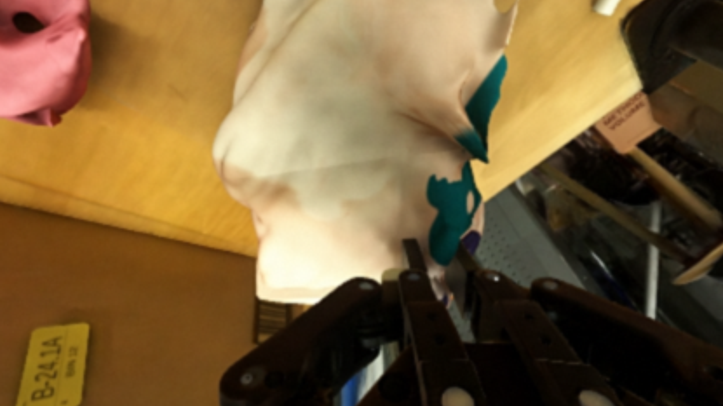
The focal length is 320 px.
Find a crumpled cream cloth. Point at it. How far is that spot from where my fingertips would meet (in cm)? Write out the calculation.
Where the fingertips would meet: at (432, 262), depth: about 16.5 cm
Crumpled cream cloth: at (424, 61), depth: about 12.6 cm
Forward = object depth - fingertip depth = 12.6 - 16.5 = -3.9 cm
Right of the fingertips: about -1.0 cm
Down from the fingertips: about -8.6 cm
Straight-line distance = sqrt(forward^2 + right^2 + down^2) = sqrt((-3.9)^2 + (-1.0)^2 + (-8.6)^2) = 9.5 cm
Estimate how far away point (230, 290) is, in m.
0.29
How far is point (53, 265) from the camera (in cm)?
22.3
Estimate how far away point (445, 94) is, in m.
0.13
